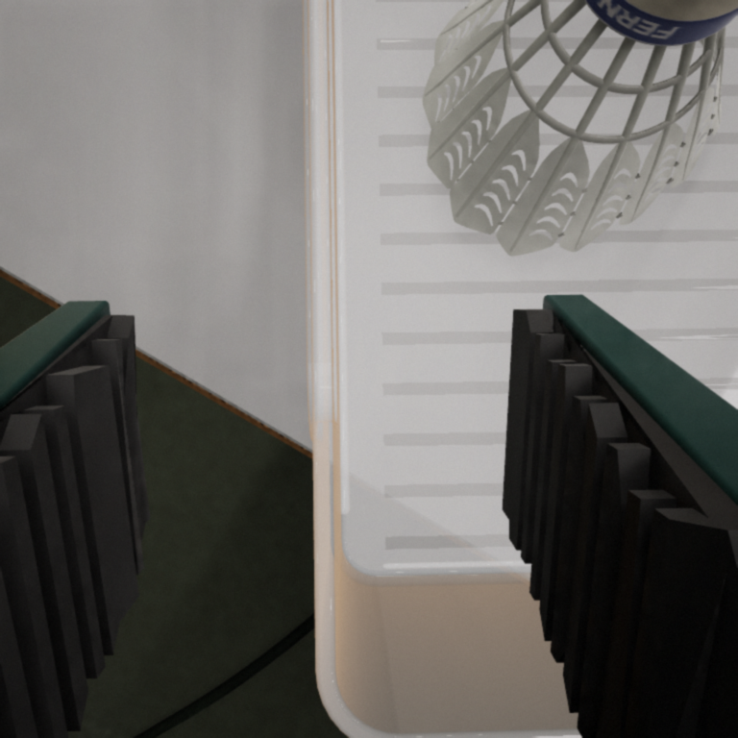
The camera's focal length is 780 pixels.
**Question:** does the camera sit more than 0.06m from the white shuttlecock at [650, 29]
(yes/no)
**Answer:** Yes

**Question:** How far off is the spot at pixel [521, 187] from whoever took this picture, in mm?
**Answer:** About 144mm

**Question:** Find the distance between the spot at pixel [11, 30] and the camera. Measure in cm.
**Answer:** About 16.7cm

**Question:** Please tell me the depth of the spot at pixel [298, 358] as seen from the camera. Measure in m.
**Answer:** About 0.164m

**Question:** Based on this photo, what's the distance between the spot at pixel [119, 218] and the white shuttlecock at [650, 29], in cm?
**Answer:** About 11.0cm

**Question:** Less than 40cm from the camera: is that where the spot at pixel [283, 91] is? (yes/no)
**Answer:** Yes

